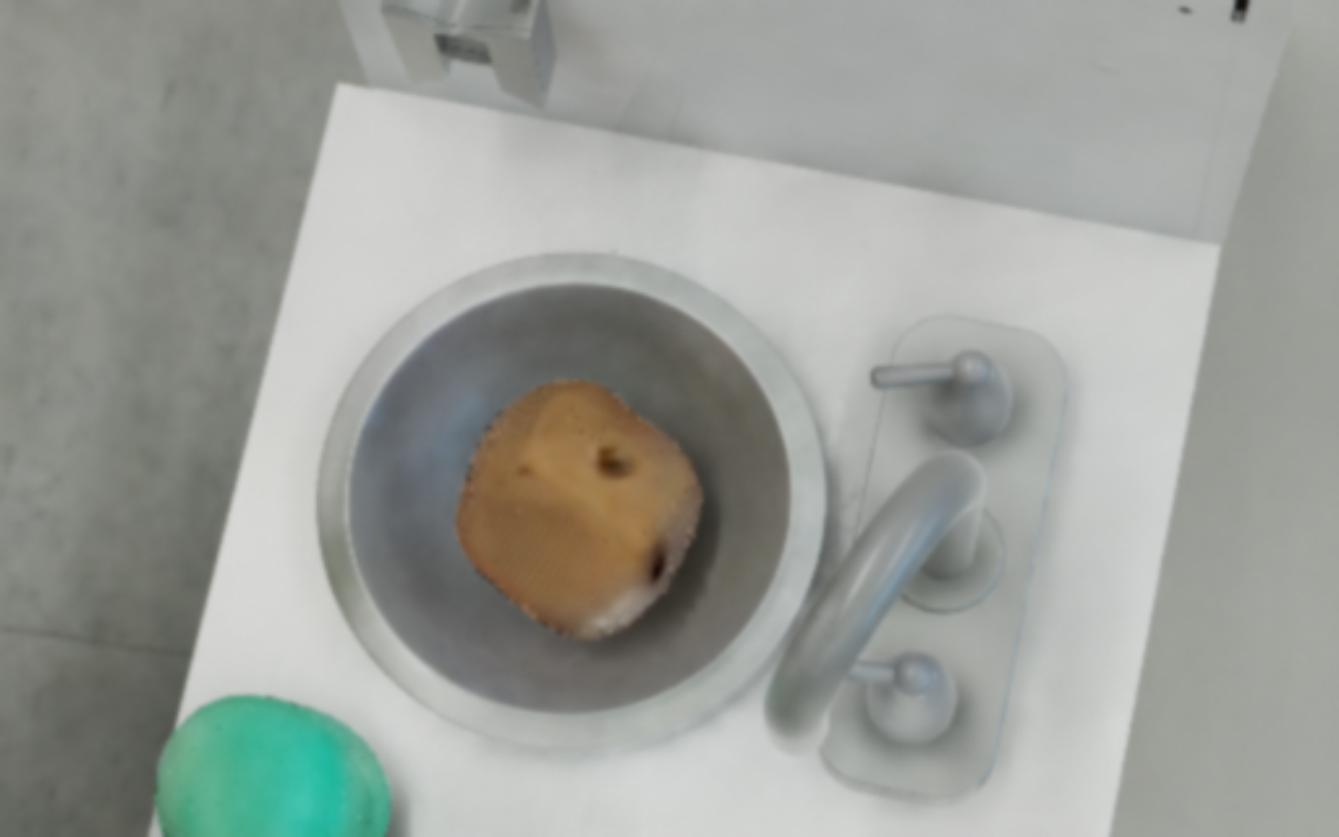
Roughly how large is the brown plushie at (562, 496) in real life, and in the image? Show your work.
Real span ~ 7.7 cm
Opposite edges: (486, 433), (668, 585)
Span in the image = sqrt((668 - 486)**2 + (585 - 433)**2) = 237 px
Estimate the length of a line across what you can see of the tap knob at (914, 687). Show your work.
Real span ~ 2.9 cm
Opposite edges: (871, 714), (947, 669)
Span in the image = sqrt((947 - 871)**2 + (714 - 669)**2) = 88 px
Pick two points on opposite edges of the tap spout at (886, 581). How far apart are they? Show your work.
Real span ~ 9.8 cm
Opposite edges: (764, 729), (981, 468)
Span in the image = sqrt((981 - 764)**2 + (729 - 468)**2) = 339 px
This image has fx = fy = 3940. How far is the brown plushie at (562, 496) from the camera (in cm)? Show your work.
Distance = focal length * real span / span in the image = 3940 * 7.7 / 237 = 128.0 cm
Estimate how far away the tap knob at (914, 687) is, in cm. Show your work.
Distance = focal length * real span / span in the image = 3940 * 2.9 / 88 = 129.8 cm
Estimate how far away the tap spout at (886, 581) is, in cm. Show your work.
Distance = focal length * real span / span in the image = 3940 * 9.8 / 339 = 113.9 cm
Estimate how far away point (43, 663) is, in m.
1.743
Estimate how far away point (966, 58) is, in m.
1.175
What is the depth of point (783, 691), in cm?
112.7
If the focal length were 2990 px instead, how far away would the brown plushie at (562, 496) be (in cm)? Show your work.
Distance = focal length * real span / span in the image = 2990 * 7.7 / 237 = 97.1 cm
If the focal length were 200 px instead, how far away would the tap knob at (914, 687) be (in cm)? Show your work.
Distance = focal length * real span / span in the image = 200 * 2.9 / 88 = 6.6 cm
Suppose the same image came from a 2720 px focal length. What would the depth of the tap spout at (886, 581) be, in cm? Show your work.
Distance = focal length * real span / span in the image = 2720 * 9.8 / 339 = 78.6 cm
